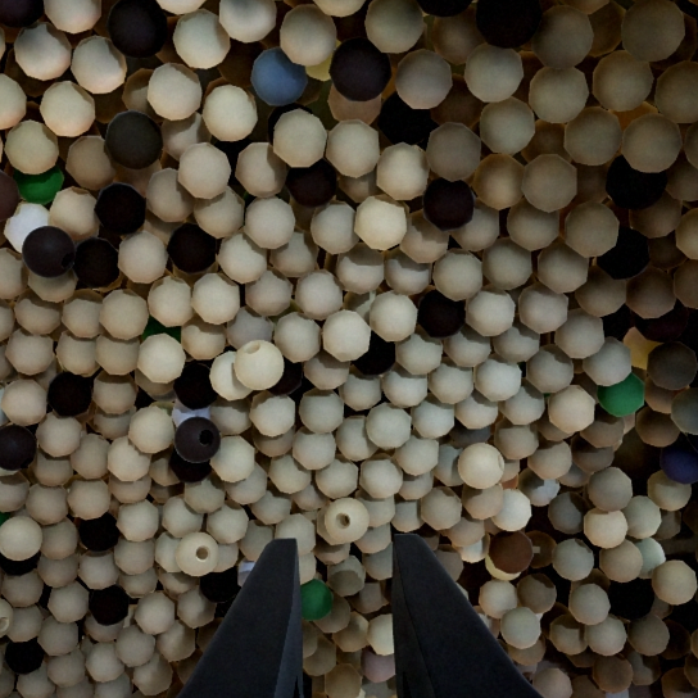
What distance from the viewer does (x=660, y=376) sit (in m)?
0.109

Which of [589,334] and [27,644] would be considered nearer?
[589,334]

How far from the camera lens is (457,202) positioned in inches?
3.78

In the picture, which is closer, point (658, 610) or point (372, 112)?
point (372, 112)

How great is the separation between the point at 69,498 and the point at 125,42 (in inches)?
2.24

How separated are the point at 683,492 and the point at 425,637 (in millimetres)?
54

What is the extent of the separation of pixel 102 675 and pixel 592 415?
2.91 inches

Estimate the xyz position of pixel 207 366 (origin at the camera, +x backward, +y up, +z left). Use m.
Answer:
(-0.115, -0.002, 0.017)

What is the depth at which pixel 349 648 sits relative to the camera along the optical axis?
0.135m

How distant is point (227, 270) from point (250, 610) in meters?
0.036

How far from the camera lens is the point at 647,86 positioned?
0.091 metres

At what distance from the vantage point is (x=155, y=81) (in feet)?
0.313

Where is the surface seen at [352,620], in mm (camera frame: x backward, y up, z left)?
(-135, -38, 0)

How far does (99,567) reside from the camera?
0.126 m

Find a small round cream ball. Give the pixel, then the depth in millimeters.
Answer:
(485, 472), 115 millimeters

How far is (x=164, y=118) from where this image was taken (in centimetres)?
10.2

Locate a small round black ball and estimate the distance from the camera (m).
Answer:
(193, 445), 0.111 m

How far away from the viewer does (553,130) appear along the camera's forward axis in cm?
9.8
